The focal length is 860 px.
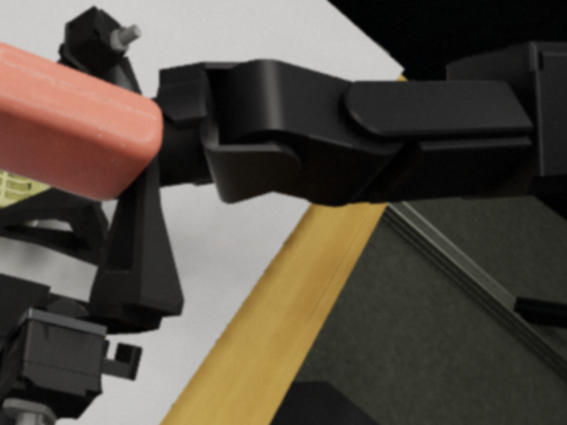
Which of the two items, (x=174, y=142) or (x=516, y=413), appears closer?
(x=174, y=142)

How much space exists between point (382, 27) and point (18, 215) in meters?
1.689

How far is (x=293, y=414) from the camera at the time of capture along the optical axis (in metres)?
1.120

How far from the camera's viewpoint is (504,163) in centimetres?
61.3

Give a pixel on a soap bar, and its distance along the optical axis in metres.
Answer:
(54,143), 0.327 metres

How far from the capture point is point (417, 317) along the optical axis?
5.801 ft

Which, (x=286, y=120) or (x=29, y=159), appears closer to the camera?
(x=29, y=159)

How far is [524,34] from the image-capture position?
203.0 cm

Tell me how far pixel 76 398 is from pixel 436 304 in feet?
5.365

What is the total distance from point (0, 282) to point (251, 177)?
24.1cm

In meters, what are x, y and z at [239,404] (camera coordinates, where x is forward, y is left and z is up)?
(0.617, 0.032, -0.140)

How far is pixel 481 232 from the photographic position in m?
2.055

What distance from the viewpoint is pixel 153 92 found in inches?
28.32

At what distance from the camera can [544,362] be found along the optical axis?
1905 mm

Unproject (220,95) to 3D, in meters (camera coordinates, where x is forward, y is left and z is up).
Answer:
(0.538, 0.039, 0.073)

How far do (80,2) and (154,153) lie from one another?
441 mm

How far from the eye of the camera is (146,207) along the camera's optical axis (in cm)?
34.3

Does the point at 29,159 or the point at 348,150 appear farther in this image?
the point at 348,150
